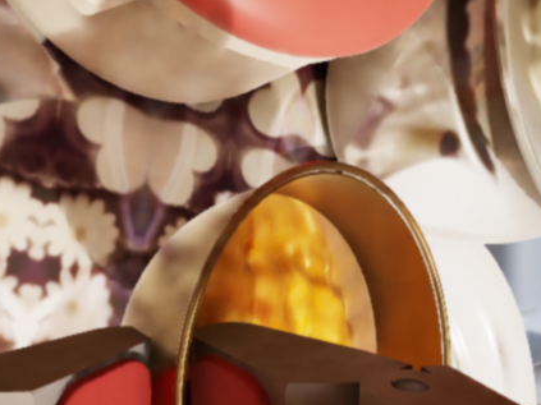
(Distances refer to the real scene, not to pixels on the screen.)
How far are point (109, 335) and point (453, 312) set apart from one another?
29.0 centimetres

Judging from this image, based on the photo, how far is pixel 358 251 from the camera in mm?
196

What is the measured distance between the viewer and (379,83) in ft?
0.86

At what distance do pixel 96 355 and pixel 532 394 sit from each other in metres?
0.36

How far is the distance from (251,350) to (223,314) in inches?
1.40

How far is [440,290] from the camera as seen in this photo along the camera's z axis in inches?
7.41

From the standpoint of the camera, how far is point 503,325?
0.36 m

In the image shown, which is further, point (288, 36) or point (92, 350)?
point (288, 36)

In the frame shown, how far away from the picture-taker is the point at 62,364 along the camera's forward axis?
0.319 ft

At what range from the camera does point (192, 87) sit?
0.21 metres

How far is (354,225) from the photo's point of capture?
188 millimetres

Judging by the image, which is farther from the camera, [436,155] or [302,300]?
[436,155]

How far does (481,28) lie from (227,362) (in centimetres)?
19.0

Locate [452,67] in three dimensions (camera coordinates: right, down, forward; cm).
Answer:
(7.5, -5.6, 23.9)

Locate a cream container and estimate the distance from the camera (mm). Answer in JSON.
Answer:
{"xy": [101, 28], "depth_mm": 181}

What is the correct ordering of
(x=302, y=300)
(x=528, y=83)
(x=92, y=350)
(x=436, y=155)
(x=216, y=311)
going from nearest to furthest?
(x=92, y=350)
(x=216, y=311)
(x=302, y=300)
(x=528, y=83)
(x=436, y=155)

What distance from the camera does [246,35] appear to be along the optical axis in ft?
0.53

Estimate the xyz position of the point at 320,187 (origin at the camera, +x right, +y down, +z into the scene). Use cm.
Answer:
(1.5, -0.4, 16.7)
